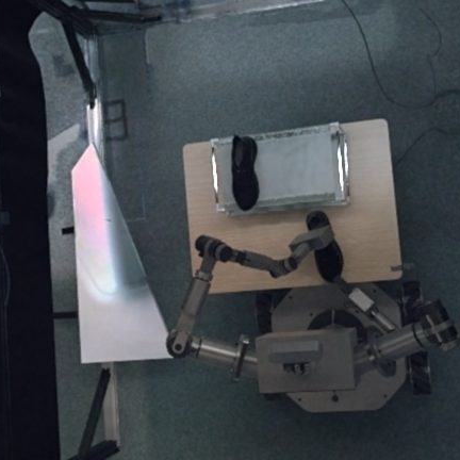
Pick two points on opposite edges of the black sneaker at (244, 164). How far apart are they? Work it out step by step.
Actual size ≈ 26.6 cm
Opposite edges: (243, 136), (246, 210)
Apparent size = √((246 - 243)² + (210 - 136)²) = 74 px
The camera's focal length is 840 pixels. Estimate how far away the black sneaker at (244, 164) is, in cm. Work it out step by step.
Depth = focal length × actual size / apparent size = 840 × 26.6 / 74 = 301.9 cm
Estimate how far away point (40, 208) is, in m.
4.115
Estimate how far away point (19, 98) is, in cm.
392.3
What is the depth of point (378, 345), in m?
2.541
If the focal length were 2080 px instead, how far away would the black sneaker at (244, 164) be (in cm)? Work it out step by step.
Depth = focal length × actual size / apparent size = 2080 × 26.6 / 74 = 747.7 cm
